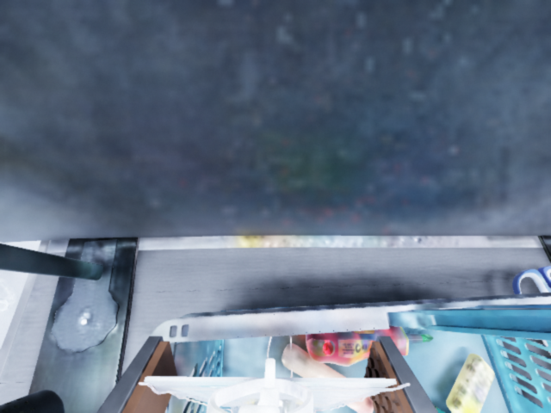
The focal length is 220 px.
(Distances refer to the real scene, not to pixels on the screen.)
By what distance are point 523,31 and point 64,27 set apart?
0.138m

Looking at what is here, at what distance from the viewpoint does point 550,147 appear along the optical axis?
0.120 m

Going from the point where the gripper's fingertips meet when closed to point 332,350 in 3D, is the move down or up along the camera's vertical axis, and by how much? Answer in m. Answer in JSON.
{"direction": "down", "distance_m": 0.078}

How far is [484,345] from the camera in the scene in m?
0.236

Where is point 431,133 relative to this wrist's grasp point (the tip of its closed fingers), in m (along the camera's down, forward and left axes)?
(-0.089, 0.020, -0.080)

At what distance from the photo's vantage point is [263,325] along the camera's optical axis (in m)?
0.104

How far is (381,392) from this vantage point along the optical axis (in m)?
0.068

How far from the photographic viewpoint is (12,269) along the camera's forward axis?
6.29 inches

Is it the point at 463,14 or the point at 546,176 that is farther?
the point at 546,176

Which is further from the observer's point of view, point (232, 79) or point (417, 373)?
point (417, 373)

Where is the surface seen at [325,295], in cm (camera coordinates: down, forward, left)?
(10.3, 25.4, -5.8)

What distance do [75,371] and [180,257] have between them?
136 mm

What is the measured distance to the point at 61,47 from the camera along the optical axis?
0.069m

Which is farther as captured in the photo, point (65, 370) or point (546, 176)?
point (65, 370)

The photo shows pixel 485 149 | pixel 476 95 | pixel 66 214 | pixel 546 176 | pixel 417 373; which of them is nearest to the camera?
pixel 476 95

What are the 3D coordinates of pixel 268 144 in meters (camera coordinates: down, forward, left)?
(-0.032, 0.116, 0.004)

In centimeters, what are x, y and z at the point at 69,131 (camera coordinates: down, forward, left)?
(-3.5, 10.2, 9.6)

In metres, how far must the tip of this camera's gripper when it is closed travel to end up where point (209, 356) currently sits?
0.112

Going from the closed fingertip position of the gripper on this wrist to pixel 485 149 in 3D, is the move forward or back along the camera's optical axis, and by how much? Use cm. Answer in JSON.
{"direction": "forward", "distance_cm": 3.2}

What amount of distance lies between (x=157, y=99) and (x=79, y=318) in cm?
26.4

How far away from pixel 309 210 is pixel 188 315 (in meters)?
0.126

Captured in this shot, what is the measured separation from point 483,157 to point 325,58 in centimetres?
11.9

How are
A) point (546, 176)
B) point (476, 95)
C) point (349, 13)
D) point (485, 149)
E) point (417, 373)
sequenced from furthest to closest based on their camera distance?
point (417, 373)
point (546, 176)
point (485, 149)
point (476, 95)
point (349, 13)

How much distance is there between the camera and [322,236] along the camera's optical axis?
0.921 ft

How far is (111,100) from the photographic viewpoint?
8.8 cm

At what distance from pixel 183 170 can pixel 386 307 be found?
0.449 feet

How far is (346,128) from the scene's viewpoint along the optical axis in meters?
0.105
